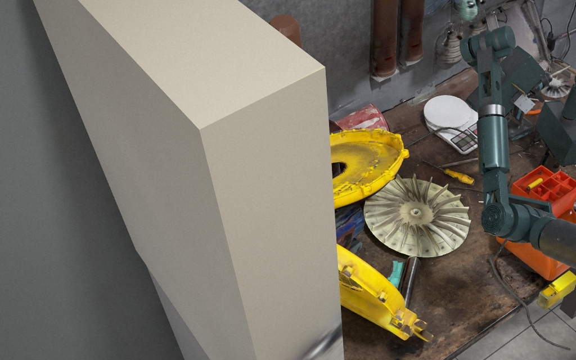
Operator: Can you see whether the yellow handled screwdriver @ (457, 175) or the steel pipe @ (406, 293) is farther from the camera?
Robot: yellow handled screwdriver
Operator: How far is the steel pipe @ (406, 293) located from the yellow handled screwdriver @ (457, 175) (feet)? Number only.
Robot: 1.4
Operator: Could you estimate how far the beige fan impeller @ (410, 213) is from the camera (feet)? Number only.
Robot: 5.6
Operator: So is the yellow blower housing cover @ (377, 165) further from the camera than 10 ft, would you say?
Robot: No
Operator: In this picture, how far from the camera is point (301, 10) (feet)? Number only.
Robot: 5.2
Operator: Estimate the distance between the camera and point (381, 351). Give it in feet. Number only.
Robot: 4.8
Operator: Determine whether point (434, 75) is positioned at a distance of less than 4.5 ft from the camera.
Robot: No
